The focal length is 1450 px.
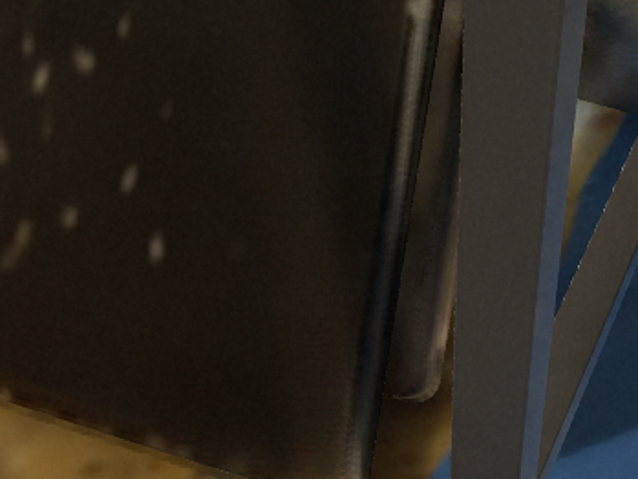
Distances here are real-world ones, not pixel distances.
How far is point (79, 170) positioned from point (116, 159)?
2.7 centimetres

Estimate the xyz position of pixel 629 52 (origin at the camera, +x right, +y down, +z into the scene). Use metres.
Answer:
(0.235, -0.142, 1.106)

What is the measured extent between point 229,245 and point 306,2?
0.15 meters

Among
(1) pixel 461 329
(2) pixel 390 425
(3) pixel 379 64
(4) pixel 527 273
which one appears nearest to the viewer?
(4) pixel 527 273

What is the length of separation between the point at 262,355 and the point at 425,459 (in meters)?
0.14

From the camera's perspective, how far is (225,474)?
3.082 feet

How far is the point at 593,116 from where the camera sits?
1149 mm

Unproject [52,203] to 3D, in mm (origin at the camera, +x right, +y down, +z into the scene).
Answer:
(-165, -22, 892)

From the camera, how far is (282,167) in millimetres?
829

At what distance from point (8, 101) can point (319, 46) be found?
0.21 meters

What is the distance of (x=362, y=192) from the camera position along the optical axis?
0.82 metres

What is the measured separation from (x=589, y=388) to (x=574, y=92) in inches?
21.18

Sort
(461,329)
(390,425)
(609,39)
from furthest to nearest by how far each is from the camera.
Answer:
1. (609,39)
2. (390,425)
3. (461,329)

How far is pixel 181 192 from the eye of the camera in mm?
857

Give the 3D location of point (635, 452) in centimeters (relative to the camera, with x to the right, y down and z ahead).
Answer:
(20.2, 13.6, 94.1)

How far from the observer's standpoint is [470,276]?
514 mm

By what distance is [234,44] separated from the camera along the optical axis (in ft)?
2.67

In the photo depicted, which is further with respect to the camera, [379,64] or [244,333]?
[244,333]

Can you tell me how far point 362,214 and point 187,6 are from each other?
15.4 centimetres

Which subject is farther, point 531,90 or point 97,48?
point 97,48

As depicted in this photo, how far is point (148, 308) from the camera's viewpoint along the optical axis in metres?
0.89

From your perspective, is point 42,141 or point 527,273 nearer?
point 527,273

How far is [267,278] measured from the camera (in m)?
0.85
